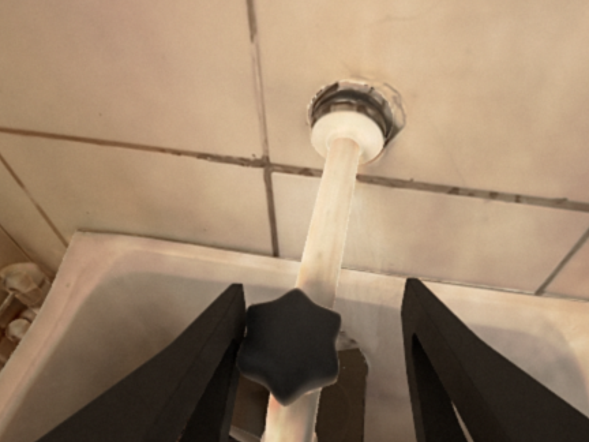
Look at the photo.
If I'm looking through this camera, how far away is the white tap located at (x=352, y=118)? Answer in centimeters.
21.0 centimeters
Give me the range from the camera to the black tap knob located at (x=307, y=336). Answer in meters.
0.104 meters
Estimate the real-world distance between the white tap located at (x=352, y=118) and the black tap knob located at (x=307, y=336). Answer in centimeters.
13.7 centimeters
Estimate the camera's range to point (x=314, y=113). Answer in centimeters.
22.5 centimeters
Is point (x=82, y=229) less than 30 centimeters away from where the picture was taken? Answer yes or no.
no
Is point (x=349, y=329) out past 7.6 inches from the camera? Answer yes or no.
yes
